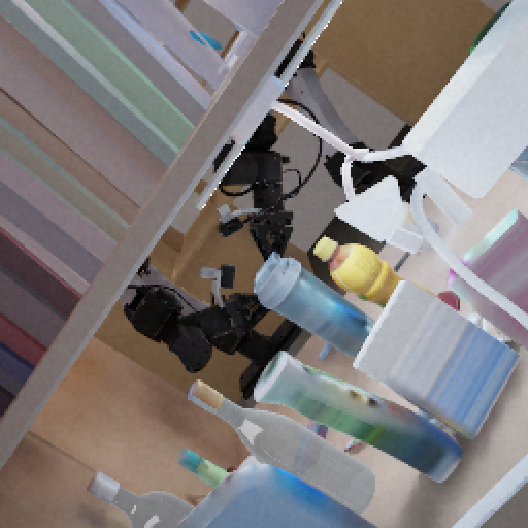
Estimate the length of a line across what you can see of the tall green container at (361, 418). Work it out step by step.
Actual size ≈ 25.5 cm
Endpoints: (262, 372), (457, 462)
Size in the image = sqrt((457 - 262)^2 + (462 - 372)^2) = 215 px
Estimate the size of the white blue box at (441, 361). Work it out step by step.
Actual size ≈ 16.7 cm
Endpoints: (377, 320), (497, 398)
Size in the image = sqrt((497 - 377)^2 + (398 - 320)^2) = 143 px
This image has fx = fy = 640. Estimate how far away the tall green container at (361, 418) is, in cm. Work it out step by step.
Distance from the camera = focal length * actual size / size in the image = 640 * 25.5 / 215 = 75.9 cm
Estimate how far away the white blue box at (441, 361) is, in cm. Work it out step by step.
Distance from the camera = focal length * actual size / size in the image = 640 * 16.7 / 143 = 74.7 cm
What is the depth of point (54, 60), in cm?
58.5
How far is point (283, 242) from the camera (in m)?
1.169
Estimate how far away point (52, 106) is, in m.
0.621
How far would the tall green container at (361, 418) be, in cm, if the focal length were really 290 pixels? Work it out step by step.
Distance from the camera = focal length * actual size / size in the image = 290 * 25.5 / 215 = 34.4 cm
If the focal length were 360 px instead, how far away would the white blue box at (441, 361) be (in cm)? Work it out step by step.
Distance from the camera = focal length * actual size / size in the image = 360 * 16.7 / 143 = 42.0 cm
